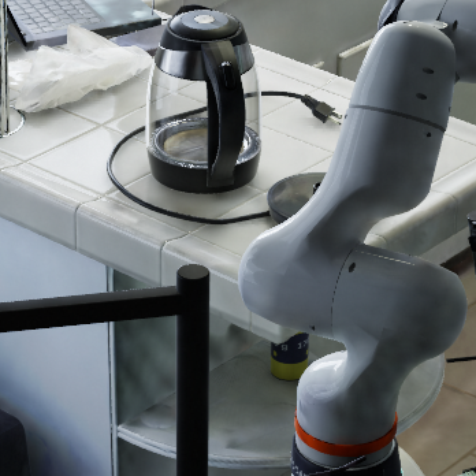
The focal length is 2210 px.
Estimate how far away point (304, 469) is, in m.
2.458
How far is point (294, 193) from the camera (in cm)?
295.9
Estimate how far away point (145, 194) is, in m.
2.991
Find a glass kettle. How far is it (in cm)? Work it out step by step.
Position in the image: (212, 138)
Edge pixels: (204, 7), (204, 194)
Span in pixels = 194 - 7 = 187 px
True span ≈ 25.2 cm
Distance from the camera = focal length · true span / span in pixels = 2210 · 25.2 / 187 = 297.8 cm
